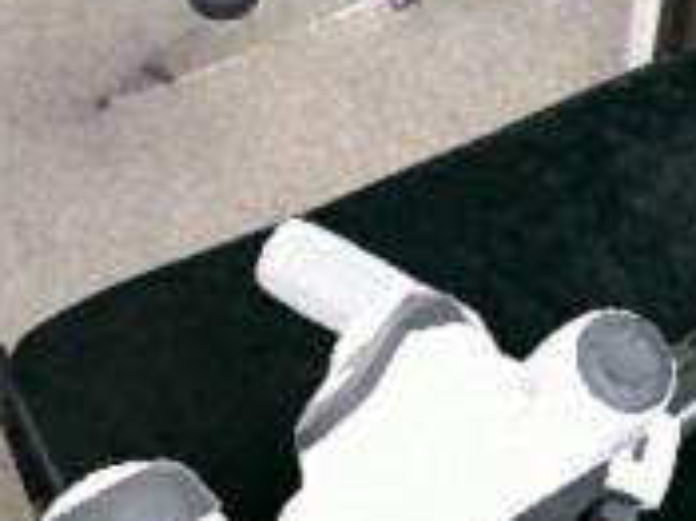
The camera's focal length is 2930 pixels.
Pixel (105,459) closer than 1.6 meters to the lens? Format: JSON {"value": false}
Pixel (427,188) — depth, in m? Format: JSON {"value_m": 2.40}
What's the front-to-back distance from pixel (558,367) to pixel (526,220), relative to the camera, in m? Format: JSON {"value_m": 0.55}
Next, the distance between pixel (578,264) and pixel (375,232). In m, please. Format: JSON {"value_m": 0.17}
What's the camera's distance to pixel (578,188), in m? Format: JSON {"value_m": 2.40}
